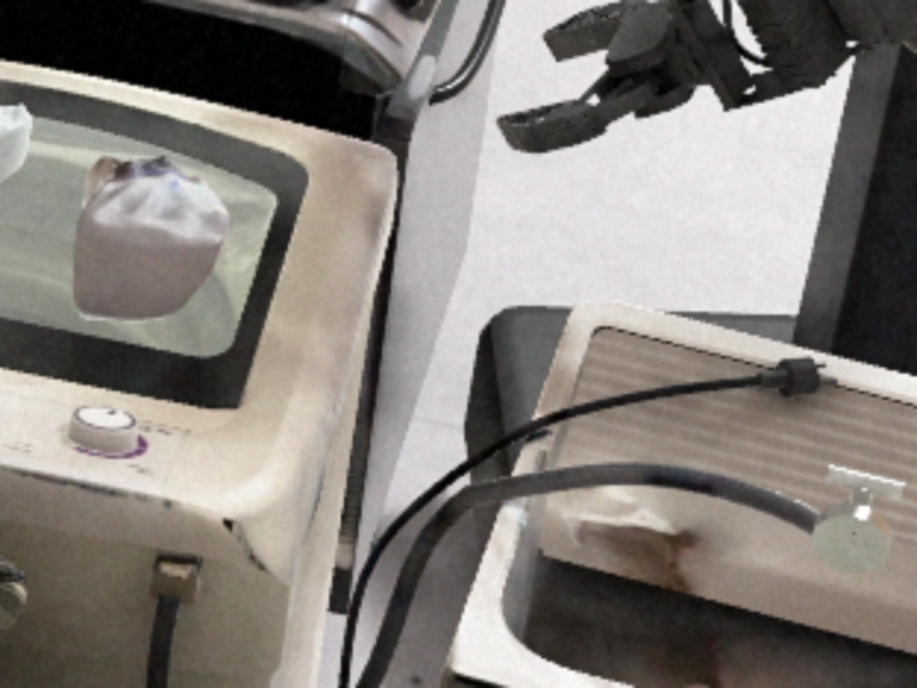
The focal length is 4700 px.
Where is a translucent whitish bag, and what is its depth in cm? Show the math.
Position in the image: (139, 210)
Endpoints: (151, 158), (151, 320)
Apparent size = 320 - 158 = 162 px
Actual size: about 12.9 cm
Distance from the camera = focal length * actual size / apparent size = 4700 * 12.9 / 162 = 374.3 cm
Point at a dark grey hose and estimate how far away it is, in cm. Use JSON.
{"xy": [659, 480], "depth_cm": 335.9}
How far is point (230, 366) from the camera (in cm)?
360.2
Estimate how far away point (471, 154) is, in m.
4.688
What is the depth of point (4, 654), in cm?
353.7
